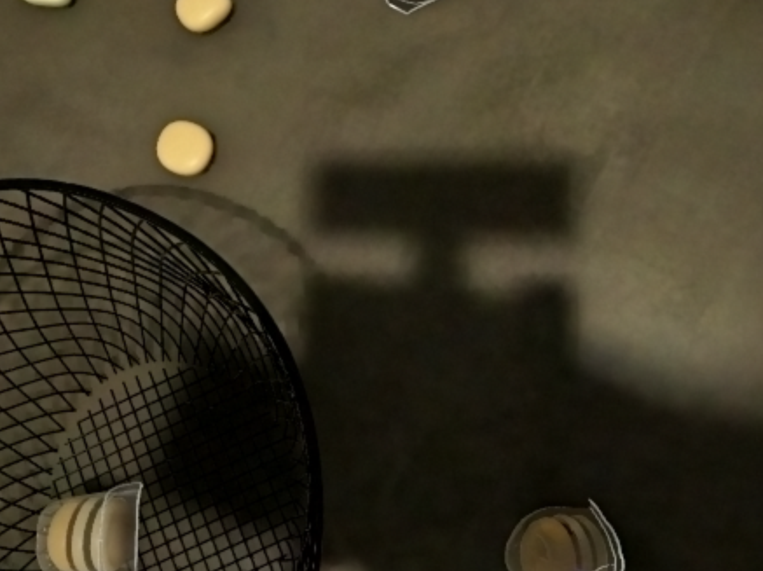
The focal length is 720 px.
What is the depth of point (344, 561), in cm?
28.1
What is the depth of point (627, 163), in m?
0.29
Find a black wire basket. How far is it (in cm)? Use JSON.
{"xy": [311, 454], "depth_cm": 18.0}
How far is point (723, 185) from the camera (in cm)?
28.7
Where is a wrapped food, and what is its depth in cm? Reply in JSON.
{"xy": [105, 526], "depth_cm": 26.6}
